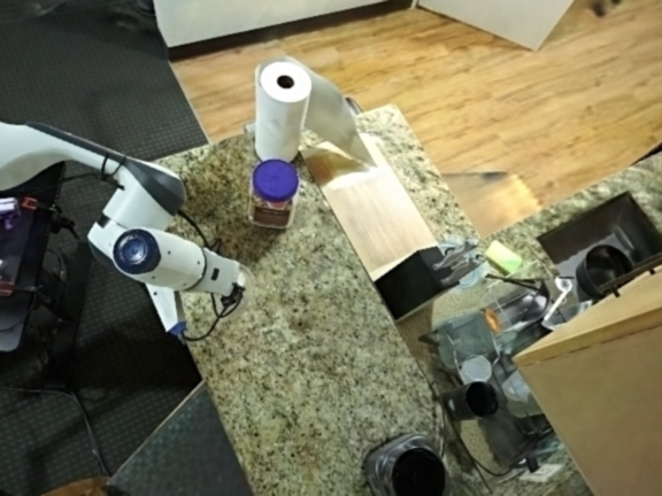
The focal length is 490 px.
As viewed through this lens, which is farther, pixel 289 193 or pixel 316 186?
pixel 316 186

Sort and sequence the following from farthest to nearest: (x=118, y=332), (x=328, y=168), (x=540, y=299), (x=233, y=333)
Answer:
(x=118, y=332), (x=328, y=168), (x=540, y=299), (x=233, y=333)

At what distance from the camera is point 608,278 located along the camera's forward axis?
1841 mm

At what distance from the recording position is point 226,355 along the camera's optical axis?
3.952ft

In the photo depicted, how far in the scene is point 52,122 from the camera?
242.4 centimetres

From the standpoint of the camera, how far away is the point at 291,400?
3.904 ft

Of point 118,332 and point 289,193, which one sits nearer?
point 289,193

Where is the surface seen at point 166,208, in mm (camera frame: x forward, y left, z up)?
(818, 269, 65)

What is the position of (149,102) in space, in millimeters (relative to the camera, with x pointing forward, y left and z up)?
(2562, 923, 744)

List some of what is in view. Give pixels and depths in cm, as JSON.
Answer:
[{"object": "knife block", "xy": [407, 297], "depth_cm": 132.2}, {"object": "clear jar", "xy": [281, 218], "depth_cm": 129.4}, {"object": "white paper towel roll", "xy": [290, 103], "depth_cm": 118.3}]

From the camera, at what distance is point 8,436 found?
1.904m

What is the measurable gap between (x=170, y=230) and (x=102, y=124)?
146.9 cm

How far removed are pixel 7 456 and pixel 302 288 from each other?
1420 mm

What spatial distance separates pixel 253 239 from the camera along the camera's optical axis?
1332mm

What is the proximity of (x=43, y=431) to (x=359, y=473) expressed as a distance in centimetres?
140.4

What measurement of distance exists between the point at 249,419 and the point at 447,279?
1.959 feet

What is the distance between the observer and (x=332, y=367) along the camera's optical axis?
1.236m

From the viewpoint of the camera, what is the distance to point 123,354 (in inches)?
81.93
